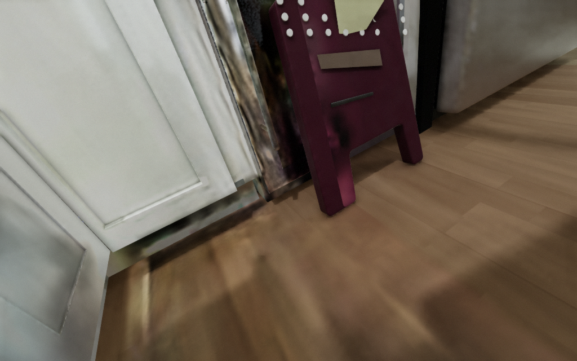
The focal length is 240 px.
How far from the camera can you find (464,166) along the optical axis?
64.0cm

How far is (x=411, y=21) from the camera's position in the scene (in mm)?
667

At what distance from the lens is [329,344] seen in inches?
14.80

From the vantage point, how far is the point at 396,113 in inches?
24.50

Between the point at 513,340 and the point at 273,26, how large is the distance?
0.64m

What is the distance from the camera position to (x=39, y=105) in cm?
37.7

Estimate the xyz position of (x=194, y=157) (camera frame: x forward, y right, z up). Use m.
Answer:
(0.508, -0.198, 0.049)

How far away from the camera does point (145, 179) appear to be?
1.614 feet

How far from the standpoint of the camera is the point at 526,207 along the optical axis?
49.2 centimetres

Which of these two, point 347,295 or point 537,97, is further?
point 537,97

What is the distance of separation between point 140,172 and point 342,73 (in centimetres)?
47.3

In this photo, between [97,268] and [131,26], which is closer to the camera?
[131,26]

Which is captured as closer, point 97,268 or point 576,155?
point 97,268

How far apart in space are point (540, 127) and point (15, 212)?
117.4 cm

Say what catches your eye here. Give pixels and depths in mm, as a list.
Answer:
- step stool (359,54): 539 mm

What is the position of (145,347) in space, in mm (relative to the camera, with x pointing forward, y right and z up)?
(443, -262, -305)

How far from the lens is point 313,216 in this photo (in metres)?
0.62

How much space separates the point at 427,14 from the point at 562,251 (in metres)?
0.62
